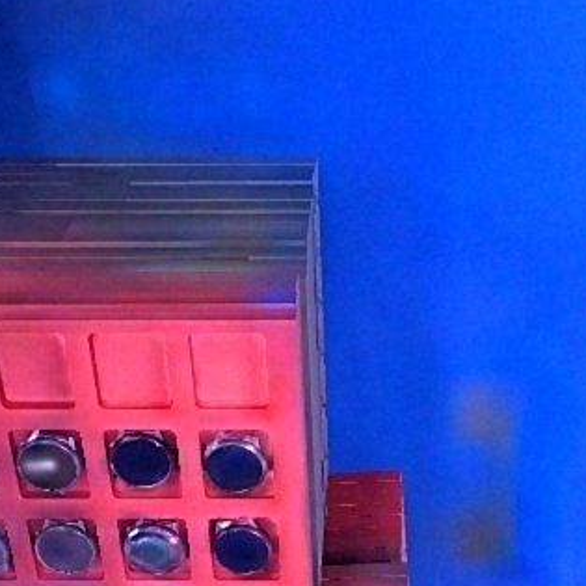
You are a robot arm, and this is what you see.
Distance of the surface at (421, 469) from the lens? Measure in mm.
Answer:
1217 mm
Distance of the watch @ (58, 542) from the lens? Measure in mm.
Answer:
911 mm
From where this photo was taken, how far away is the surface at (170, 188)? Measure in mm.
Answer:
1028 mm
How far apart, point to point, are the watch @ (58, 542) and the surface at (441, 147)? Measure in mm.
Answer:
464 mm
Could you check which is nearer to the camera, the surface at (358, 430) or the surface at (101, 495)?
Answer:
the surface at (101, 495)
